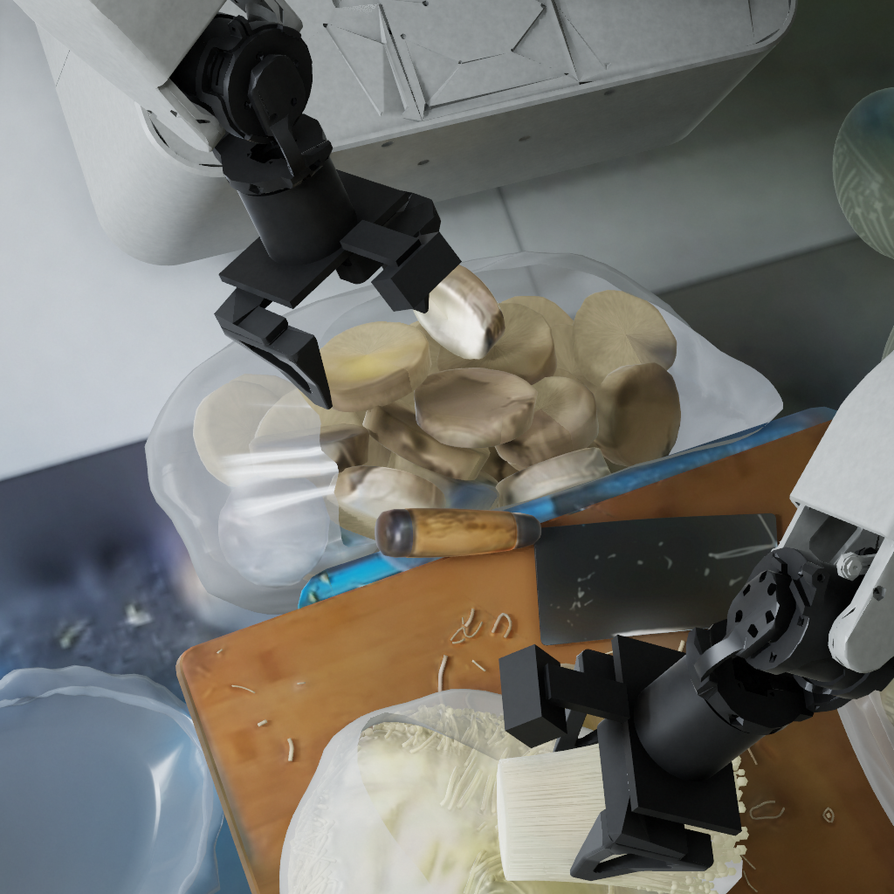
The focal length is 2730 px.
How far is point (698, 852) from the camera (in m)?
1.42
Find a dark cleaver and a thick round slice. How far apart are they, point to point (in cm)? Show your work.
Dark cleaver: pixel (697, 567), depth ~ 181.5 cm
Thick round slice: pixel (364, 353), depth ~ 193.8 cm
Gap across the image ~ 26.9 cm
Depth gap = 193.8 - 181.5 = 12.3 cm
Distance = sqrt(gap across the image**2 + depth gap**2) = sqrt(26.9**2 + 12.3**2) = 29.6 cm
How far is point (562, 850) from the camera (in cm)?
145.7
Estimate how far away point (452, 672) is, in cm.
175.3
